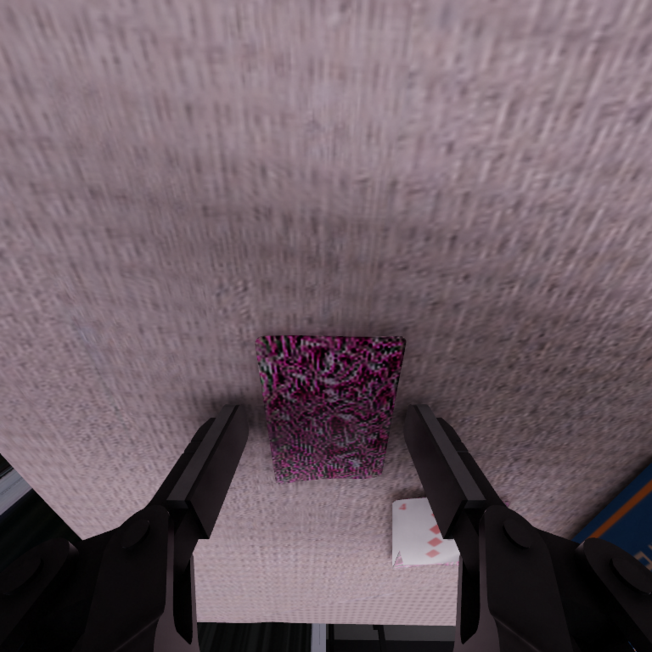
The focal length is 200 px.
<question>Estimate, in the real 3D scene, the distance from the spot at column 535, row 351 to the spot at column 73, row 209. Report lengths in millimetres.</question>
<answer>~169 millimetres.</answer>
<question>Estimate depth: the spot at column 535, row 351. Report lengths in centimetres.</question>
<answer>~8.2 centimetres.</answer>
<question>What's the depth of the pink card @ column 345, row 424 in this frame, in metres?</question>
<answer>~0.094 metres.</answer>
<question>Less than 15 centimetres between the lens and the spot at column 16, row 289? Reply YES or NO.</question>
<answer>YES.</answer>
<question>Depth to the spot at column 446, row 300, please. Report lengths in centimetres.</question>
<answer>~7.3 centimetres.</answer>
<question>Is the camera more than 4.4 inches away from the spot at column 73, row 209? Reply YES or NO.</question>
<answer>NO.</answer>
